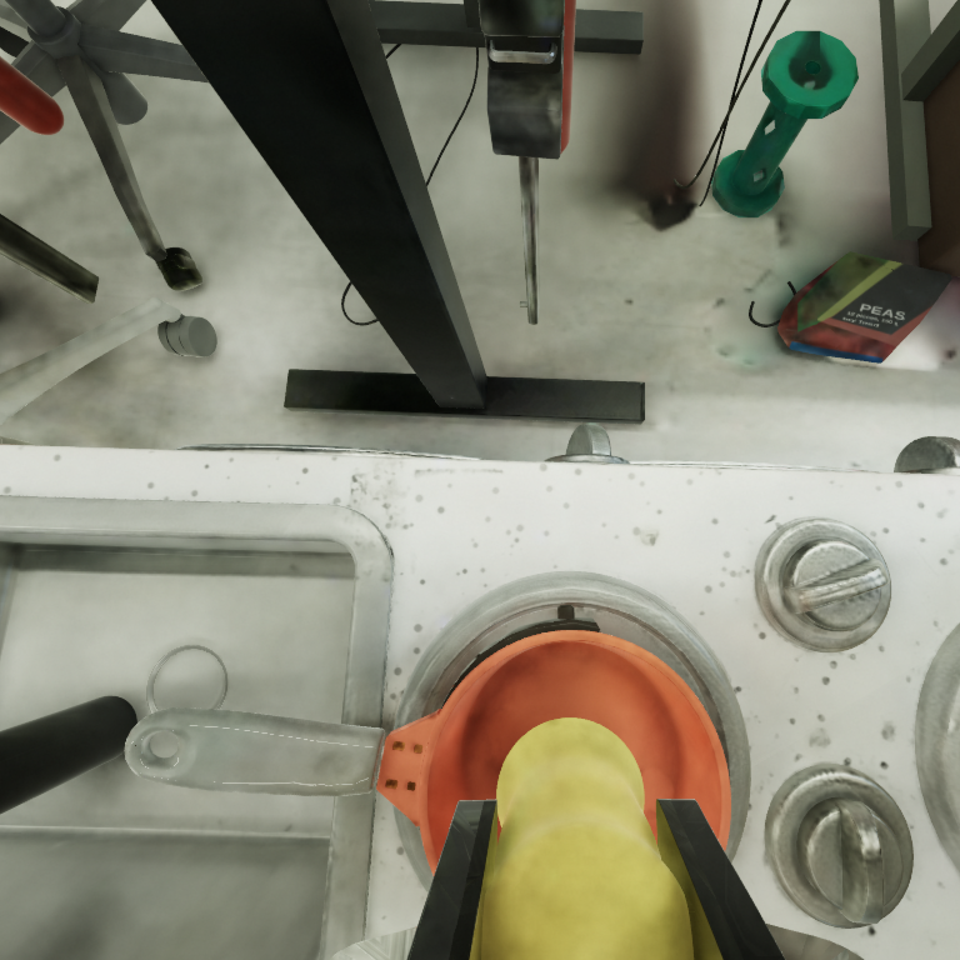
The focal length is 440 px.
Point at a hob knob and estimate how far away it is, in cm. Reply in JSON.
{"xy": [858, 880], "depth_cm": 14.9}
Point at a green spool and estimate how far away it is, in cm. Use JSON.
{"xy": [824, 75], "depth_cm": 64.0}
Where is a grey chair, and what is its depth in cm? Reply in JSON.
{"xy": [44, 51], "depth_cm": 68.3}
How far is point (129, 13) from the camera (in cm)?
75.3
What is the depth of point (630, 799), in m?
0.082
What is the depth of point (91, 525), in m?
0.178
